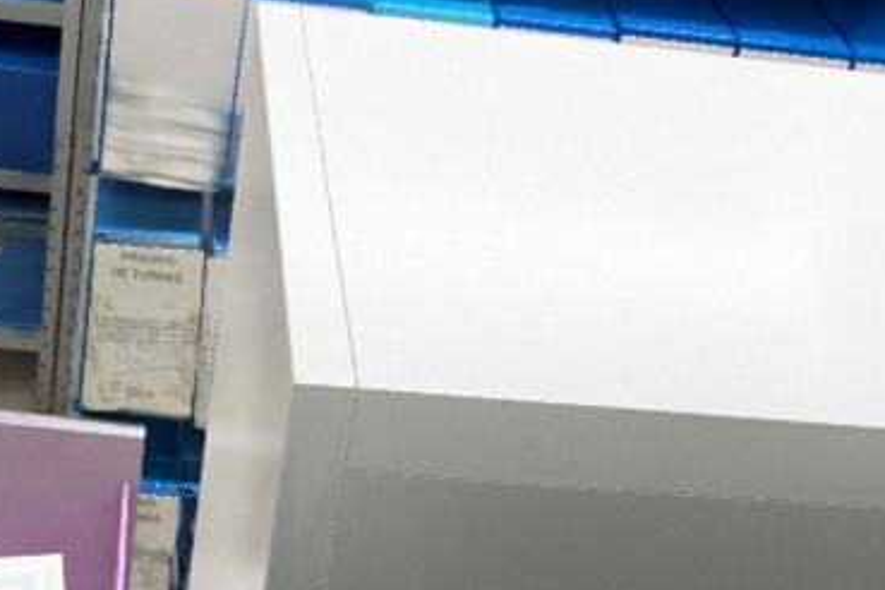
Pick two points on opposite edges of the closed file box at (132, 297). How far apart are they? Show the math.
Actual size ≈ 13.2 cm
Edges: (86, 293), (200, 303)
Size in the image = √((200 − 86)² + (303 − 293)²) = 114 px
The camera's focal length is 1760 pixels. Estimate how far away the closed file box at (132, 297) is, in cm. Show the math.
Depth = focal length × actual size / size in the image = 1760 × 13.2 / 114 = 203.8 cm
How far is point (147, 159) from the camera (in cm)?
195.5
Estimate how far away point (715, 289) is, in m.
0.79
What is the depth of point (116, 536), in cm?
186.5
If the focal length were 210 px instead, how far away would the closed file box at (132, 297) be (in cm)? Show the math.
Depth = focal length × actual size / size in the image = 210 × 13.2 / 114 = 24.3 cm
